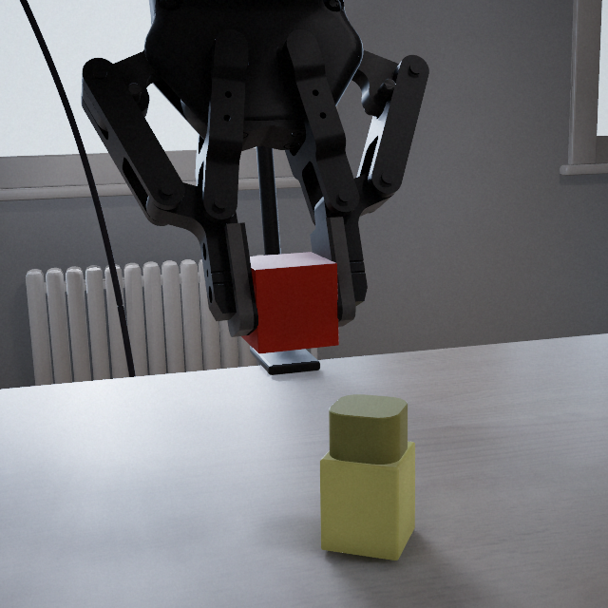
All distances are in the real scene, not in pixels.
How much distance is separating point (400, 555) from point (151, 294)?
166.8 cm

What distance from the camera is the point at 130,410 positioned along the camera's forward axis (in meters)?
0.521

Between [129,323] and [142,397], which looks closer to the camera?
[142,397]

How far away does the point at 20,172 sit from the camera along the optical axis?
191.8cm

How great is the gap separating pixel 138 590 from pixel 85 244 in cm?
175.3

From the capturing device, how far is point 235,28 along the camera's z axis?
32.6 centimetres

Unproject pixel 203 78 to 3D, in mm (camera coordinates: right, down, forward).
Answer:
(-36, -82, 318)

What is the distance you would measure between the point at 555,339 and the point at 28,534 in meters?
0.427

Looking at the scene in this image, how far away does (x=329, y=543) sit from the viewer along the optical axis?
13.39 inches

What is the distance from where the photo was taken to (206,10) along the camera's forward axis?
0.324 m

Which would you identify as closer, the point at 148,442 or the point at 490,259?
the point at 148,442

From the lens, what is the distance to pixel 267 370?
0.587m

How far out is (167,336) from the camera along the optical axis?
1993 millimetres

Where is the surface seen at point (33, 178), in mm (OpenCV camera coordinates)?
(-591, -275, 1926)

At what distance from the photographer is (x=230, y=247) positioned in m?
0.308

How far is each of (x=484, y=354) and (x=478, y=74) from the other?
5.450 ft

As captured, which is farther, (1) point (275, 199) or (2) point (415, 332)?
(2) point (415, 332)

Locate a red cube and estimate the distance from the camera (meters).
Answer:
[291, 286], 0.308 meters
